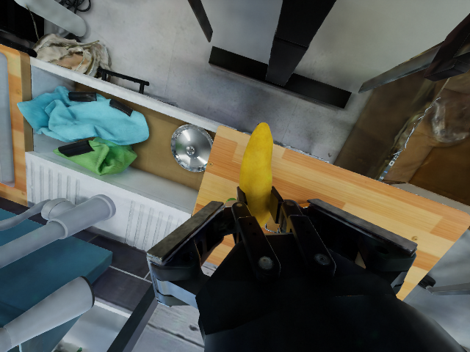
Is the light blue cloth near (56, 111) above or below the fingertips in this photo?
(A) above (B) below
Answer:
A
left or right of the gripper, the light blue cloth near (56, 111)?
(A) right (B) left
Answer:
B
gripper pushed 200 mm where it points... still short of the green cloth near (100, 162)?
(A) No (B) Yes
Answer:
A
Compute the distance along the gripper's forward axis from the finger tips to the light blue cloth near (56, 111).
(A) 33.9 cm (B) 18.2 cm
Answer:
B
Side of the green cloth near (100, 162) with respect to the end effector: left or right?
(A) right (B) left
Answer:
B
